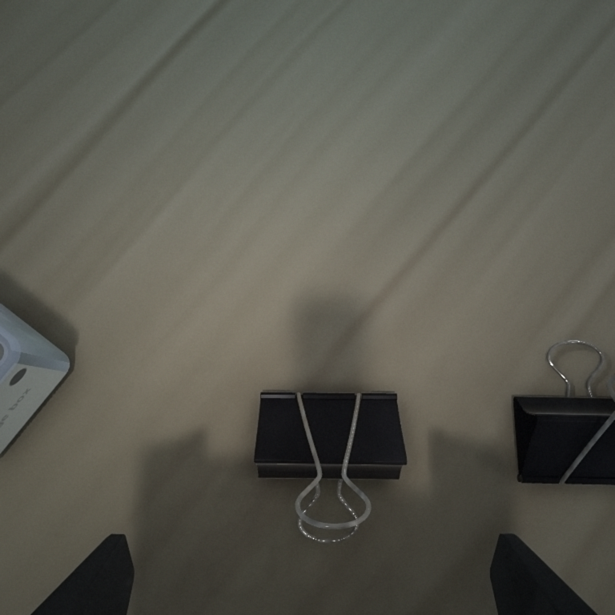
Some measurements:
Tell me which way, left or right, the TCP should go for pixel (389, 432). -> right
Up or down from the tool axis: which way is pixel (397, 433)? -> down
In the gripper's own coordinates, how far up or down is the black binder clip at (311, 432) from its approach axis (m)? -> 0.020 meters down
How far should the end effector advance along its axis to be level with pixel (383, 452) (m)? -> around 0.051 meters
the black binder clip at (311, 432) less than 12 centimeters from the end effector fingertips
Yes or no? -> yes
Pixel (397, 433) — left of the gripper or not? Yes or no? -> no
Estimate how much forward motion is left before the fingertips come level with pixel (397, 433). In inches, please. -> around 2.3 inches
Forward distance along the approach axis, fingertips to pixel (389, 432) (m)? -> around 0.059 meters
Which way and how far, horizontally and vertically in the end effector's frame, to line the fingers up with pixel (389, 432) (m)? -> 0.027 meters right, then 0.020 meters down
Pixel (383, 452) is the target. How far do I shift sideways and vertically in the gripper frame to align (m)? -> 0.024 meters right, then 0.021 meters down
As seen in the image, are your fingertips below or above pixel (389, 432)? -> below
